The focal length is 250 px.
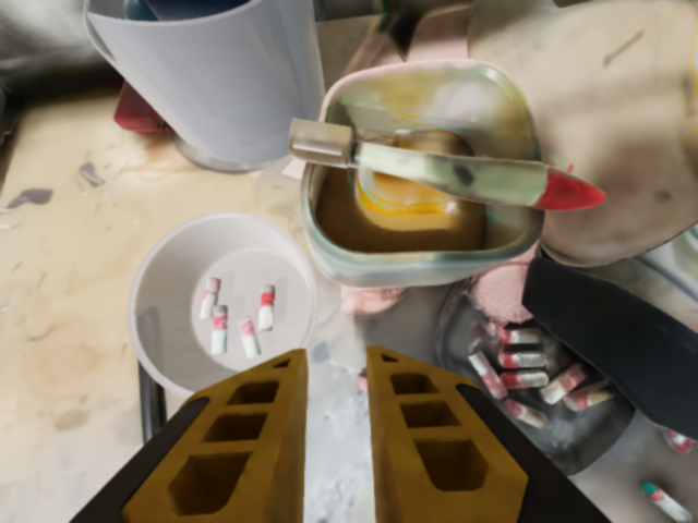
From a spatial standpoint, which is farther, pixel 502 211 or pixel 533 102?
pixel 533 102

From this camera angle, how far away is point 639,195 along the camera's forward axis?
0.130 metres

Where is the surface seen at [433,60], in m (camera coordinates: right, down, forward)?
(0.044, -0.105, 0.133)

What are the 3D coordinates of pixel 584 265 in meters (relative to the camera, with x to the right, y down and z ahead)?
(0.151, 0.002, 0.164)

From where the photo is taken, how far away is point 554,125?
16.0 centimetres

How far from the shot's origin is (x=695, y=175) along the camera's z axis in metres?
0.114

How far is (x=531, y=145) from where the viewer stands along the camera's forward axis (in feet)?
0.406

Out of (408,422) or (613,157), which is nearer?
(408,422)

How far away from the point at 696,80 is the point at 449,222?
12.2 cm

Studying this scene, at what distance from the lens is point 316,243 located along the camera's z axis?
108 mm

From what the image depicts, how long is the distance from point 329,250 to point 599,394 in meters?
0.166

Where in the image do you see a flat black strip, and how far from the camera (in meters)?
(664,393), 0.136 meters

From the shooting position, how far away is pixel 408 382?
0.072m

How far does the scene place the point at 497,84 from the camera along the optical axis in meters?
0.135

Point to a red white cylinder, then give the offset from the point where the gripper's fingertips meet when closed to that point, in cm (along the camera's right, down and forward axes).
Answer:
(565, 378), offset (12.3, 3.0, 4.7)

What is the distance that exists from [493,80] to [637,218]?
104 millimetres

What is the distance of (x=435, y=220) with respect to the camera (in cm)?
16.0

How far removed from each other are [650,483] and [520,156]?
195 millimetres

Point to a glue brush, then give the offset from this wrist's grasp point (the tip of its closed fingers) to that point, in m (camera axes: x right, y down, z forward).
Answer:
[416,167], offset (0.033, -0.074, 0.015)

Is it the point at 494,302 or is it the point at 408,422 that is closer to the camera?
the point at 408,422
